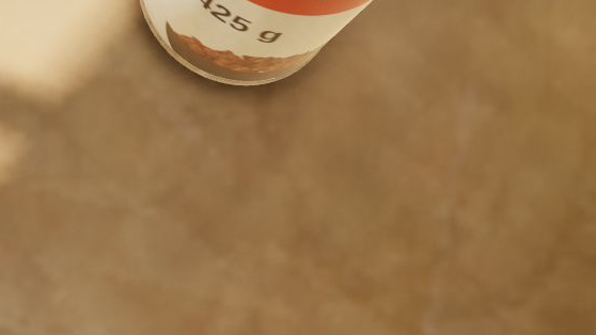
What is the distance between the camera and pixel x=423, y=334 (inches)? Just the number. 15.1
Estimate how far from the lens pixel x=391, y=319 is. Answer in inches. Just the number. 15.0
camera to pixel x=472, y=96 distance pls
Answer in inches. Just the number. 16.1
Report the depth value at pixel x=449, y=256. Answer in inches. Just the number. 15.5
